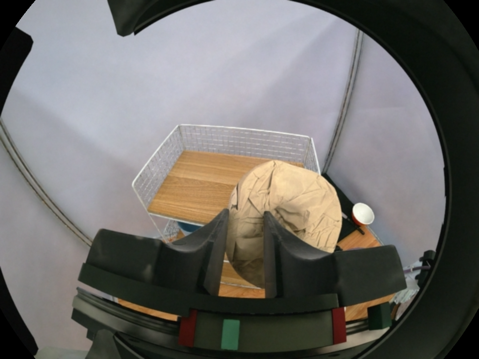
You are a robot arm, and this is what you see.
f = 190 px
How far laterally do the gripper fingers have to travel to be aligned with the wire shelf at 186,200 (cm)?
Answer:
left: 11.0 cm
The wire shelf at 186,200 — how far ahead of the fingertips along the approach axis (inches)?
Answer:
4.2 in
